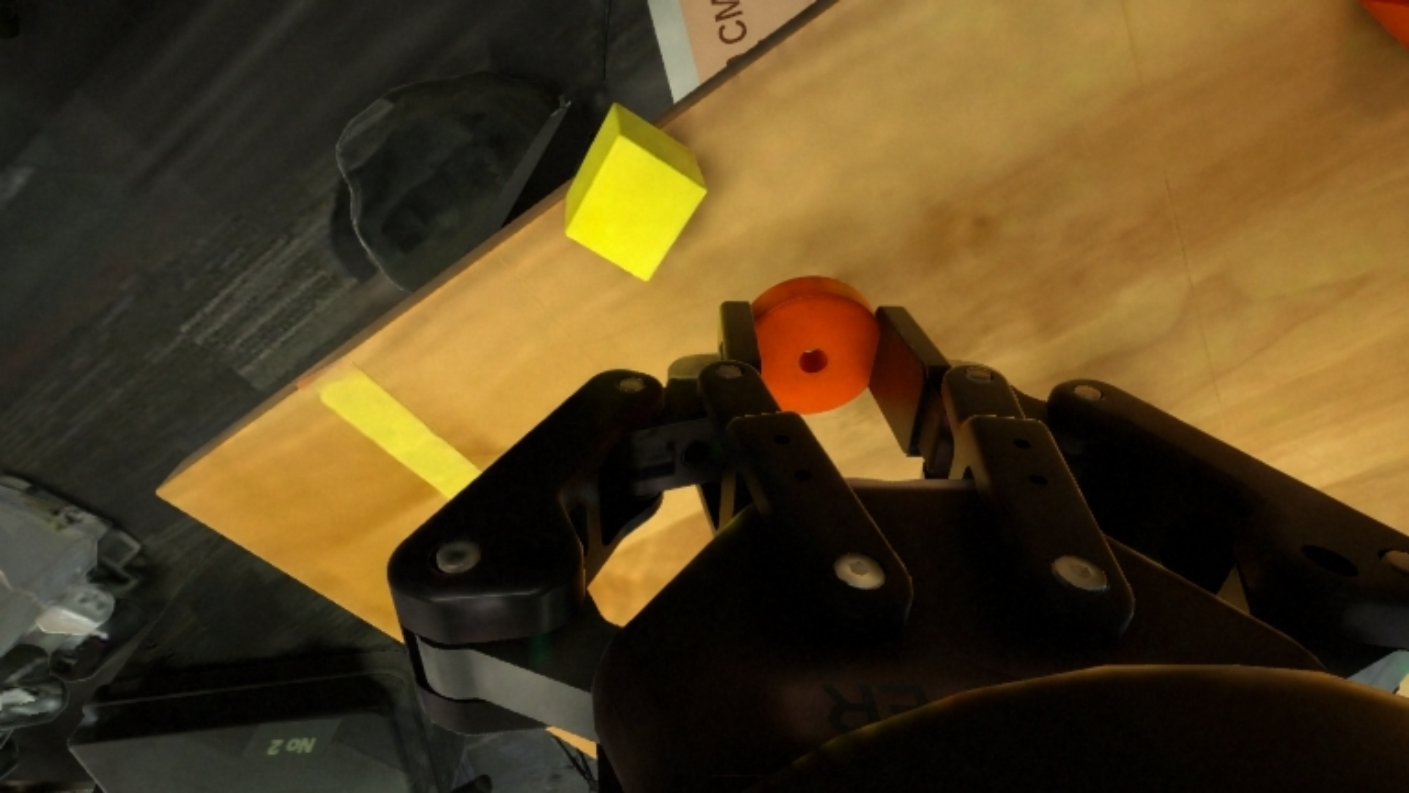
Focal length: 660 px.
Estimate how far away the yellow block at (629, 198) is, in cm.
20.1
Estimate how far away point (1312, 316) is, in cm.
25.3
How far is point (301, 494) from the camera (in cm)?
29.5
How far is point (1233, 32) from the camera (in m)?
0.194
